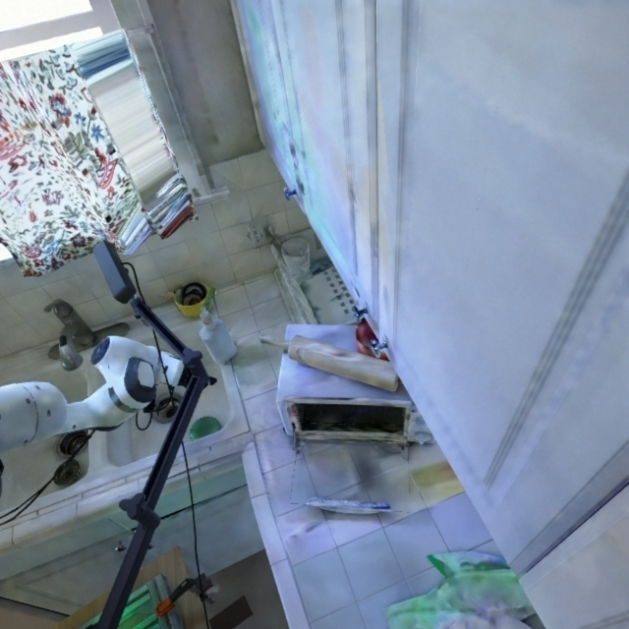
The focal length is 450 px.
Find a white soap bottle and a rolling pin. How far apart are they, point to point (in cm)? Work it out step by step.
White soap bottle: at (225, 347), depth ≈ 134.1 cm
Rolling pin: at (312, 355), depth ≈ 104.7 cm
Gap across the image ≈ 25.7 cm
Depth gap = 134.1 - 104.7 = 29.4 cm
Distance = √(gap across the image² + depth gap²) = √(25.7² + 29.4²) = 39.0 cm
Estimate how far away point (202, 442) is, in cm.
121.4
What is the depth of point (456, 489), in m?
1.062
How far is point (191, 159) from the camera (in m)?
1.210
